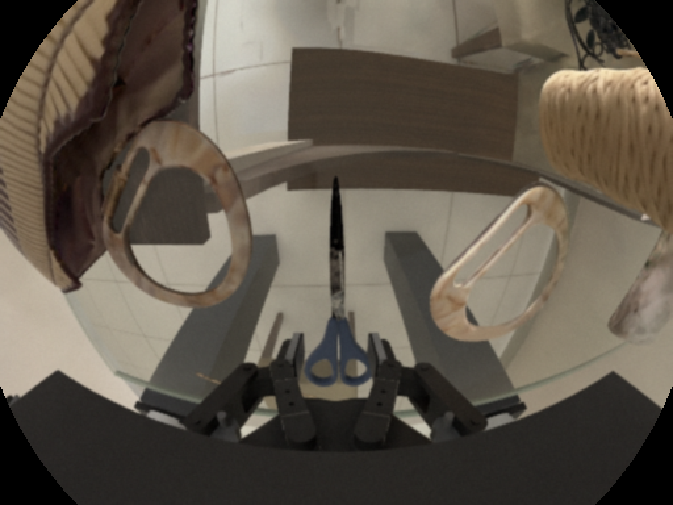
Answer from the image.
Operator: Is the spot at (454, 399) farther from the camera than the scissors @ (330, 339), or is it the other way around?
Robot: the scissors @ (330, 339)
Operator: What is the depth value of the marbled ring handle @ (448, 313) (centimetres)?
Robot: 19.6 cm
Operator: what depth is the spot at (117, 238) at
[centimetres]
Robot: 16.0 cm
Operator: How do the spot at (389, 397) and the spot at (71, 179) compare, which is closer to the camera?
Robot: the spot at (389, 397)
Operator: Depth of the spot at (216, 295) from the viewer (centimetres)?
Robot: 18.7 cm
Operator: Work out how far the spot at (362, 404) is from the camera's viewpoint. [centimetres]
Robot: 10.2 cm
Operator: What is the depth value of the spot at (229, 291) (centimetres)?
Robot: 18.5 cm
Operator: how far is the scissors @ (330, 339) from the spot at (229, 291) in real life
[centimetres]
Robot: 9.4 cm
